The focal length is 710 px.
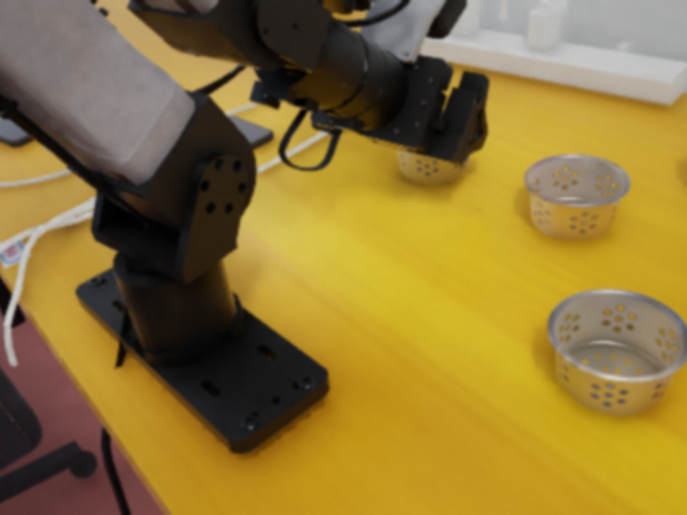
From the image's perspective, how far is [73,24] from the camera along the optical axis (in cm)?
30.2

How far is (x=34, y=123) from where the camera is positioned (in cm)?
32.6

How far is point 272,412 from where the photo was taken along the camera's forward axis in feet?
1.260

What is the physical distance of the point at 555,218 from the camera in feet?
1.674

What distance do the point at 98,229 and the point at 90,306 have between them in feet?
0.276

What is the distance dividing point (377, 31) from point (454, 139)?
0.322 ft

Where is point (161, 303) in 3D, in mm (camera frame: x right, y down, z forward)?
(-101, 26, 397)

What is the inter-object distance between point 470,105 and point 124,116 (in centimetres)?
26.1

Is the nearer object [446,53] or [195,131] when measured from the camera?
[195,131]

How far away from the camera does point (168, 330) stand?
1.340ft

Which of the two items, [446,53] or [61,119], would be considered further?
[446,53]

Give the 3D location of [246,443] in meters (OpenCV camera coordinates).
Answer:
(-0.050, 0.097, 0.373)

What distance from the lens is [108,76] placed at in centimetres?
32.1

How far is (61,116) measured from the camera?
313 millimetres

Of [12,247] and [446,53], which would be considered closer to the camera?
[12,247]

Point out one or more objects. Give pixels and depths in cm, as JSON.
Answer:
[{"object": "power strip", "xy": [599, 68], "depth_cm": 69.9}, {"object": "white charging cable", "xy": [61, 218], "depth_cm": 59.6}]

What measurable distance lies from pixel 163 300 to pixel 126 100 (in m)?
0.116

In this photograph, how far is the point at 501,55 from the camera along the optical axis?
762 millimetres
